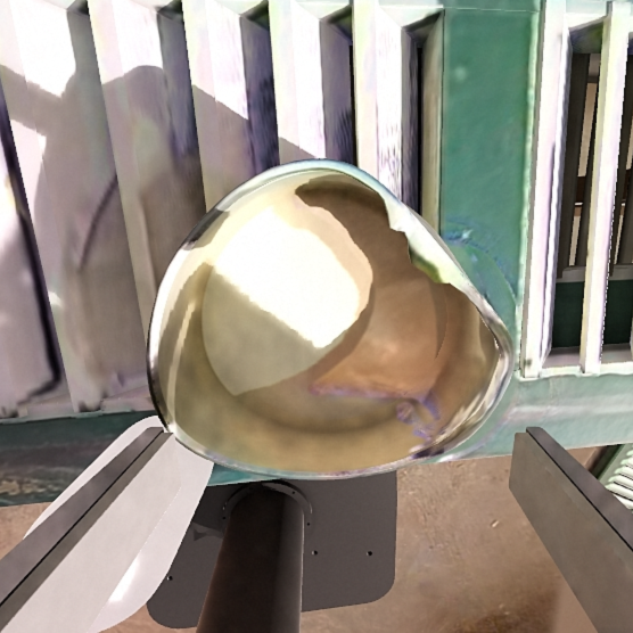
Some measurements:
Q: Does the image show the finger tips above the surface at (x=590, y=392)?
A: No.
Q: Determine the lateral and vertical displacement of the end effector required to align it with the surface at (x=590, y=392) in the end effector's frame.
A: 0.166 m to the right, 0.048 m down.
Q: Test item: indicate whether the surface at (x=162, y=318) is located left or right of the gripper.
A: Left.
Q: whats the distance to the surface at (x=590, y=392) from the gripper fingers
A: 0.216 m.
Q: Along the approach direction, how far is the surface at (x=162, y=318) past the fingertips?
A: 0.048 m.
